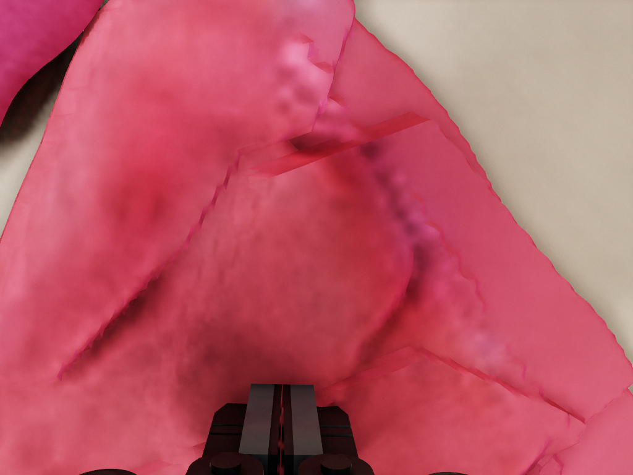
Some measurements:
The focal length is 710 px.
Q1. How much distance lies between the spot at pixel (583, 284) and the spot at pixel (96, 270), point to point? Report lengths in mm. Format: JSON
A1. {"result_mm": 119}

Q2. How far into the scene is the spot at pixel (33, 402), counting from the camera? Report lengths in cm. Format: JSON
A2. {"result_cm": 15.8}

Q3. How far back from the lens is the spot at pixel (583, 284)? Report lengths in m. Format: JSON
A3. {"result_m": 0.181}

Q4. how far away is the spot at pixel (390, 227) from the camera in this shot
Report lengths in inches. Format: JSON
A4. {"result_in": 6.0}

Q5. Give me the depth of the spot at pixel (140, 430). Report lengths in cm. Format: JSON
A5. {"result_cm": 15.7}

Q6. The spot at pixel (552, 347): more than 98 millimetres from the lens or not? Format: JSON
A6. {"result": true}

